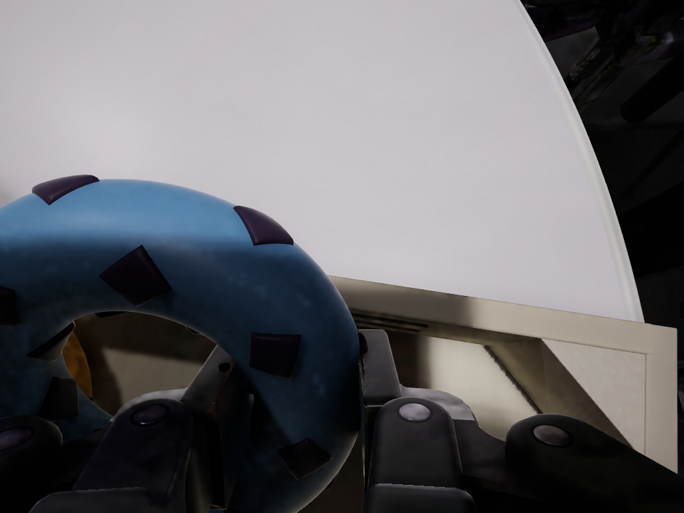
**Question:** depth of the spot at (606, 106)
Give it in m.
**Answer:** 0.881 metres.

**Question:** How far into the scene is the spot at (493, 503), counting from the camera (m)?
**Answer:** 0.064 metres.

**Question:** So which is further, the spot at (279, 146) or the spot at (289, 363)?
**Answer:** The spot at (279, 146).

